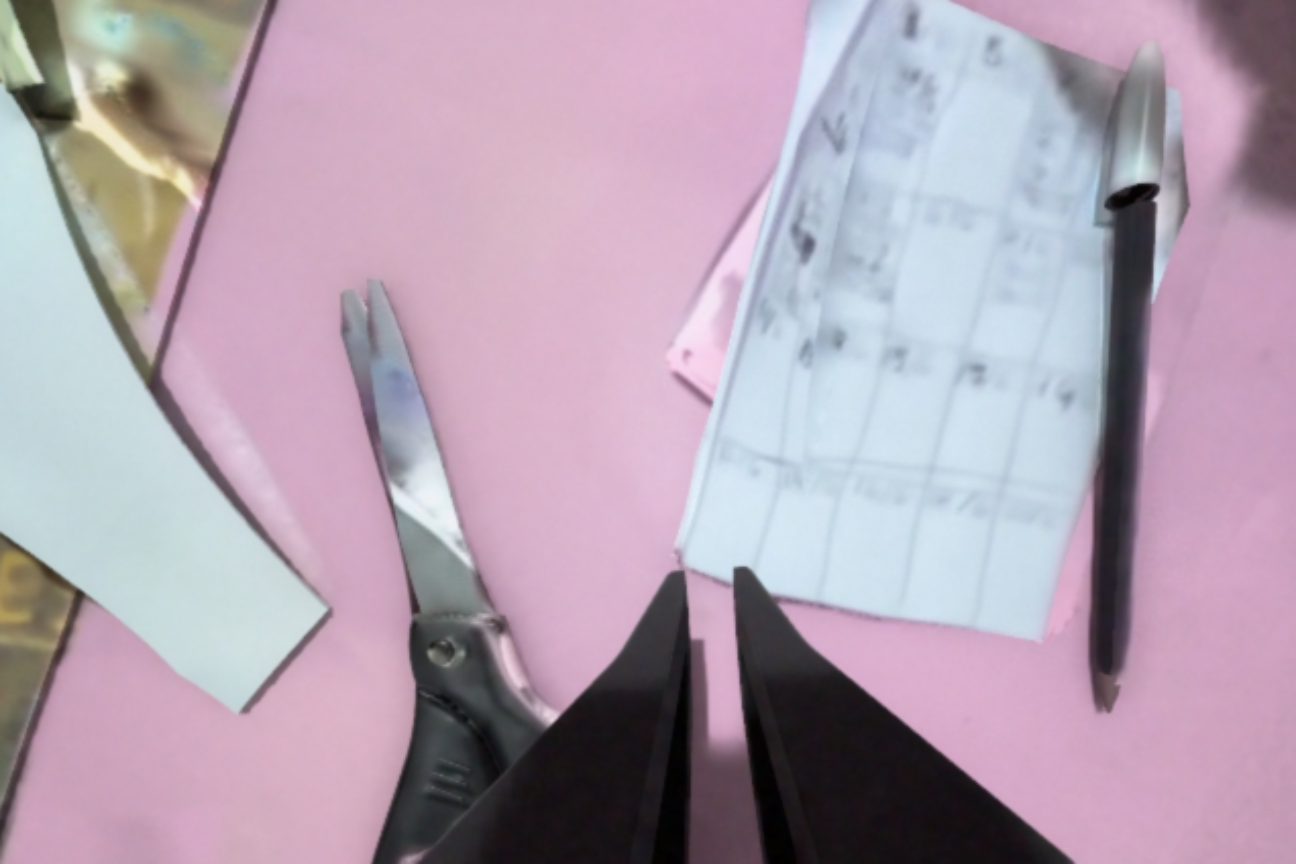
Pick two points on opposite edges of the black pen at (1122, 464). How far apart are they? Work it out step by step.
Physical span ≈ 13.9 cm
Opposite edges: (1109, 712), (1136, 200)
Span in pixels = √((1136 - 1109)² + (712 - 200)²) = 513 px
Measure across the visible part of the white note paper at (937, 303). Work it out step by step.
Physical span ≈ 16.2 cm
Opposite edges: (860, 613), (1006, 26)
Span in pixels = √((1006 - 860)² + (613 - 26)²) = 605 px
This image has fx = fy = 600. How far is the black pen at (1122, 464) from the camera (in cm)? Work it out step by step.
Distance = focal length · physical span / span in pixels = 600 · 13.9 / 513 = 16.3 cm
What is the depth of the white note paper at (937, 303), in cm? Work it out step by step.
Distance = focal length · physical span / span in pixels = 600 · 16.2 / 605 = 16.1 cm
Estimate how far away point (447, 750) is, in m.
0.158
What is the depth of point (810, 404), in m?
0.162
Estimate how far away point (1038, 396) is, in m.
0.168
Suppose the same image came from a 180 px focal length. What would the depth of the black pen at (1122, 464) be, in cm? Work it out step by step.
Distance = focal length · physical span / span in pixels = 180 · 13.9 / 513 = 4.9 cm
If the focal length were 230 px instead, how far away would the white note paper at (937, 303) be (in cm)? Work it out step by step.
Distance = focal length · physical span / span in pixels = 230 · 16.2 / 605 = 6.2 cm
